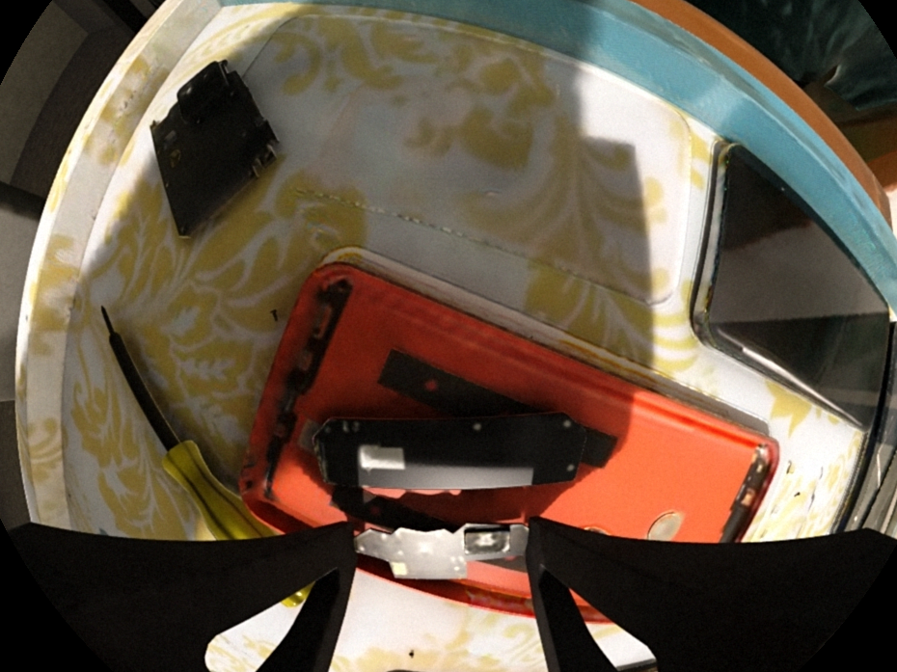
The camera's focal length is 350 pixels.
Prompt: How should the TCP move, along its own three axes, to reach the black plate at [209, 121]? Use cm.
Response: left by 8.3 cm; up by 12.7 cm; forward by 0.6 cm

